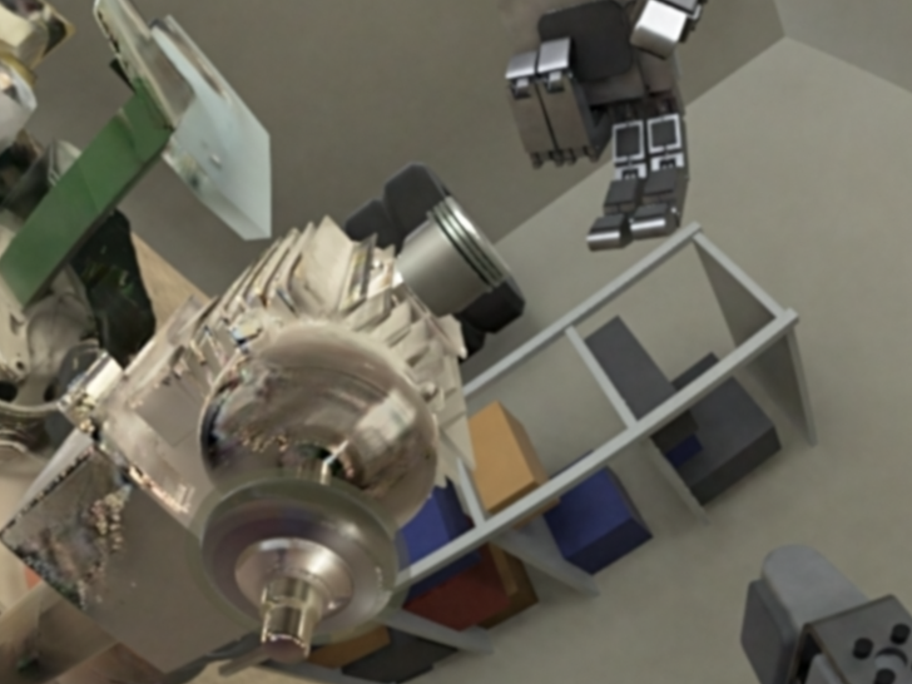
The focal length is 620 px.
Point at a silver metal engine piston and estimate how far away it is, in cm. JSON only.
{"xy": [462, 268], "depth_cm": 39.0}
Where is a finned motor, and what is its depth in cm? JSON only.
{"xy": [337, 346], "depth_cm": 32.4}
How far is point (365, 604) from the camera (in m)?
0.258
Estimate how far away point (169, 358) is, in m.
0.368
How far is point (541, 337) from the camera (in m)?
1.620
